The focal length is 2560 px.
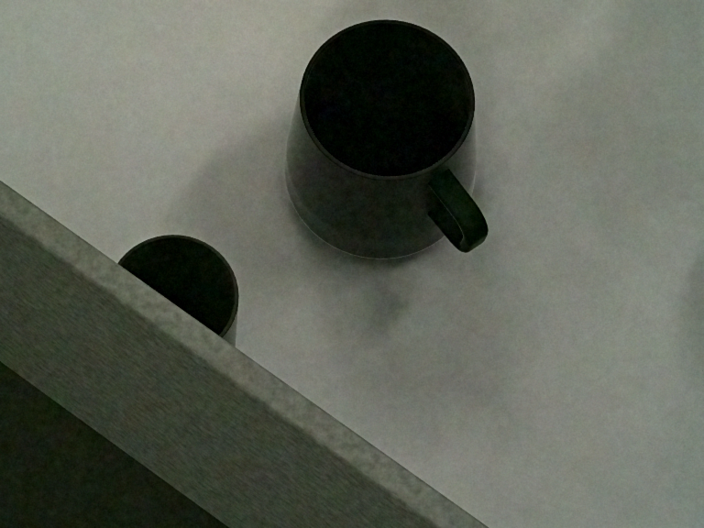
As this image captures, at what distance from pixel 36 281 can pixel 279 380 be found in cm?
16.8

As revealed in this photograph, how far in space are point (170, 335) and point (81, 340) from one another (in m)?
0.14

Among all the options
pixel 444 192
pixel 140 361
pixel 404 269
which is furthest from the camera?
pixel 404 269

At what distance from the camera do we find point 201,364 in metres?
1.29

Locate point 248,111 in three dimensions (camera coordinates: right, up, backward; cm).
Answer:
(-6.8, 10.0, -167.3)

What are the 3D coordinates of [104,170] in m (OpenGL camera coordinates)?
(-0.161, 0.061, -1.655)

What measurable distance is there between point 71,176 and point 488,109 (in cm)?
27.6

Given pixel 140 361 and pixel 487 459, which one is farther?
pixel 487 459

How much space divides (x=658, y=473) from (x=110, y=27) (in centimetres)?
46.3

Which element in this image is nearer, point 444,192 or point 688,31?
point 444,192

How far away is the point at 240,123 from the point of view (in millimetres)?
1669

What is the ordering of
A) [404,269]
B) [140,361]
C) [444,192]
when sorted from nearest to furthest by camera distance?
[140,361] → [444,192] → [404,269]

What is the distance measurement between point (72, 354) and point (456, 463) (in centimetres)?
27.5

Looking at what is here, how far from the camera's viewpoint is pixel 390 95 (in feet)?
5.49

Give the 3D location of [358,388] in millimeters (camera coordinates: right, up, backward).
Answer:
(4, -78, -1612)

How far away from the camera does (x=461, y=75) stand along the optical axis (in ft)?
5.13

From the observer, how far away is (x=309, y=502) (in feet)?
4.54

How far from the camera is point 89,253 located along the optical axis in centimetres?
129.6

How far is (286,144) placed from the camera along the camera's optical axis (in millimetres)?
1666

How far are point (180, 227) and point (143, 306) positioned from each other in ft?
1.18

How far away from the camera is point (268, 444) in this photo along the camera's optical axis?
1.33 m

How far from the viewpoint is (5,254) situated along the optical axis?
136.1 centimetres

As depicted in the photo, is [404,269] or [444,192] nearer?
[444,192]
